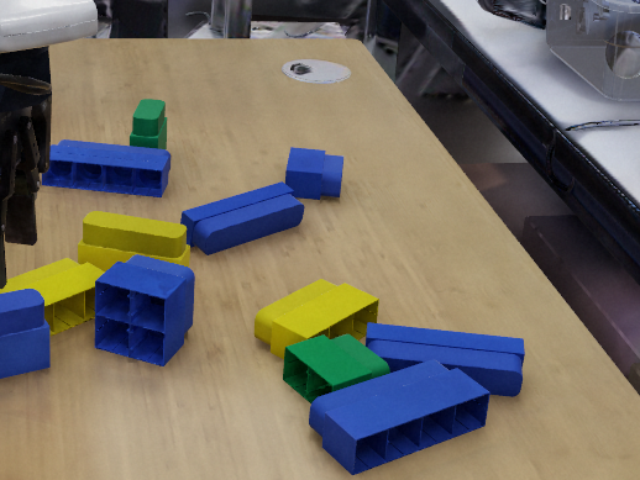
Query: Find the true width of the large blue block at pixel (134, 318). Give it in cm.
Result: Something like 8.6 cm.
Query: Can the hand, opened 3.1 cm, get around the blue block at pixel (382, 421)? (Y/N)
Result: N
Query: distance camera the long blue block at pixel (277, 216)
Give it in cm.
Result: 122.9 cm.
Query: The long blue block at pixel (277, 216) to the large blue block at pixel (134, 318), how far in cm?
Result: 25.7 cm or so.
